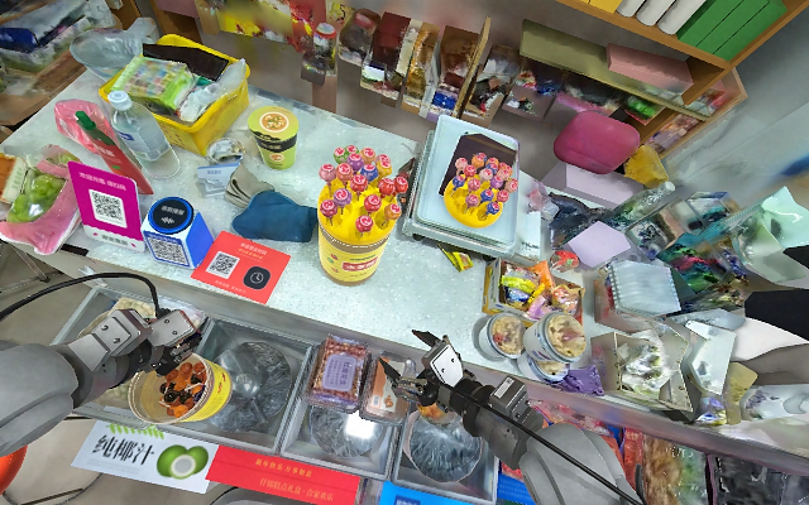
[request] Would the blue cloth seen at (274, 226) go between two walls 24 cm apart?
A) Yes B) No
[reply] A)
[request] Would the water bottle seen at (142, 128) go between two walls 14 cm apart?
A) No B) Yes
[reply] B)
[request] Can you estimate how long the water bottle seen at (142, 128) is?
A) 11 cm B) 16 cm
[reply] B)
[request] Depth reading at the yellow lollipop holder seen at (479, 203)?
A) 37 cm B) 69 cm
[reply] B)
